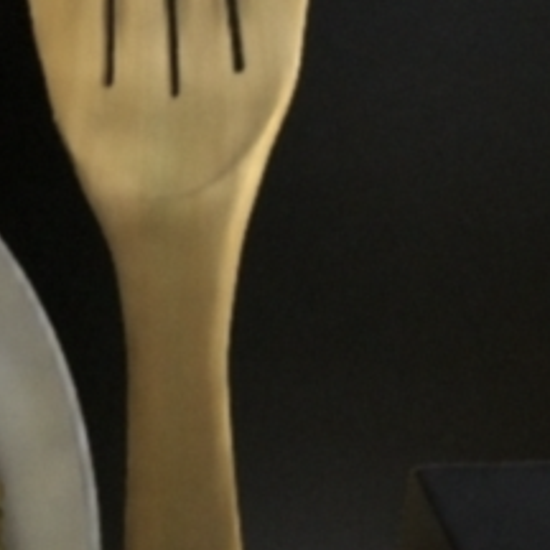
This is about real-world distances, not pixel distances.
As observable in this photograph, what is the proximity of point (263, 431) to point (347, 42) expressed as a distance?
213 millimetres

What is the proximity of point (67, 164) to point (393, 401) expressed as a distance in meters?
0.201

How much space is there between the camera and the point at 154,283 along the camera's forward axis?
0.155m

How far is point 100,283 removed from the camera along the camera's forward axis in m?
0.415

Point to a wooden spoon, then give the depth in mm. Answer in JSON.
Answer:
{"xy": [169, 266], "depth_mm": 155}

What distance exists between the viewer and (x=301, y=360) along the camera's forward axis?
41.8 cm

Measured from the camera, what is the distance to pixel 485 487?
50 millimetres

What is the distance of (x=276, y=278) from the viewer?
1.395 ft

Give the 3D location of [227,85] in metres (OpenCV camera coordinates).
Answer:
(-0.010, -0.038, 0.165)

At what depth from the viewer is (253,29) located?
167 millimetres

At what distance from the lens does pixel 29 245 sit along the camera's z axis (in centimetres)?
41.5

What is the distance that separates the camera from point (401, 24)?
0.466 m

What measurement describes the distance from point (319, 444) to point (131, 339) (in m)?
0.268

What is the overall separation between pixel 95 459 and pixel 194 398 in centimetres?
26.3

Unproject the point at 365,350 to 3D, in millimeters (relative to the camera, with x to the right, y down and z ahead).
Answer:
(42, 35, 422)
